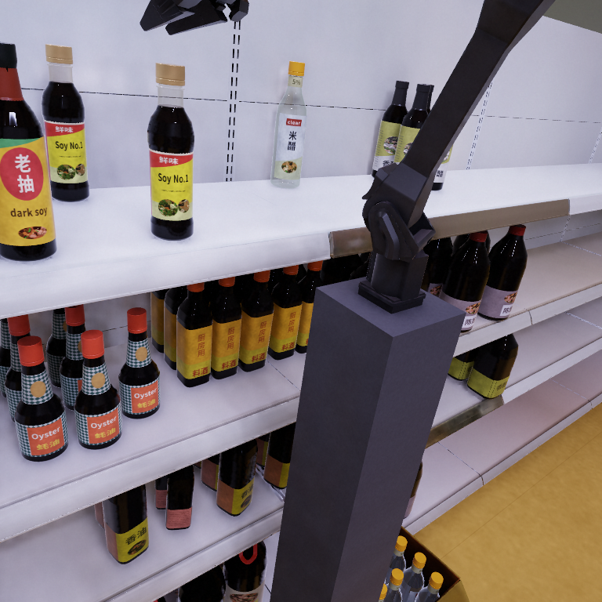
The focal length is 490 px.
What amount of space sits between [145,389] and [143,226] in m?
0.290

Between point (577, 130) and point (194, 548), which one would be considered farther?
point (577, 130)

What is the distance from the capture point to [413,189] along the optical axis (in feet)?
1.816

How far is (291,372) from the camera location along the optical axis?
1.082 m

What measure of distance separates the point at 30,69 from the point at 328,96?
633mm

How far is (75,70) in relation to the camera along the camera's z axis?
827 mm

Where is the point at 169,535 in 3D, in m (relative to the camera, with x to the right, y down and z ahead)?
(-0.280, 0.501, 1.053)

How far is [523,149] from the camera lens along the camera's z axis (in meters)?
1.774

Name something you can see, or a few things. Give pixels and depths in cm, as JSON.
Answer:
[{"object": "oyster sauce bottle", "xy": [143, 393], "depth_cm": 86.9}, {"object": "clear vinegar bottle", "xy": [281, 177], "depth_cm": 108.6}, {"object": "soy bottle", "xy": [165, 133], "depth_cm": 65.5}]

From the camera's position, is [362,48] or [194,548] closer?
[194,548]

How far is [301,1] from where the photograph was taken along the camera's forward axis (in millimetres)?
1019

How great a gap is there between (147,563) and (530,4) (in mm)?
1093

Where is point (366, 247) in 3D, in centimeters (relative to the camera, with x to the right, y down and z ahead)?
(12.2, -10.0, 92.0)

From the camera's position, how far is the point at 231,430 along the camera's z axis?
0.915 m

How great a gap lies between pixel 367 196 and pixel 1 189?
1.379 feet

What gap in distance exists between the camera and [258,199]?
3.265 feet

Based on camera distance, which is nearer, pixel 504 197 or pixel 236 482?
pixel 236 482

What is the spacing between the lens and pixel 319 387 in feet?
2.260
